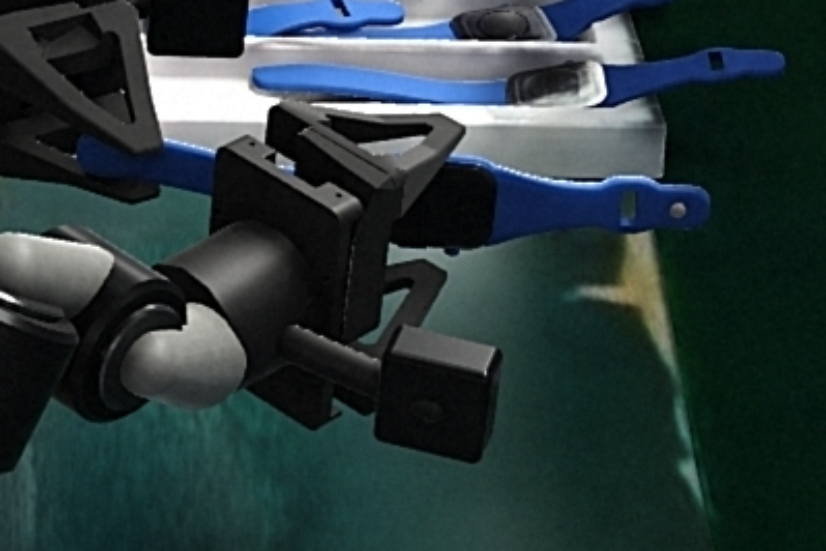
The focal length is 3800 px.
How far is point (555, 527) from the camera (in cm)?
157.1
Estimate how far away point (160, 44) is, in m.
1.610
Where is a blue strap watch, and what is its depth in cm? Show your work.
Pixel: (524, 85)
Edges: (306, 91), (782, 73)
Size in pixels = √((782 − 306)² + (91 − 73)²) = 476 px
Actual size ≈ 22.5 cm
Depth = focal length × actual size / size in pixels = 3800 × 22.5 / 476 = 179.6 cm
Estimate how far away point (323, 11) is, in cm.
183.2
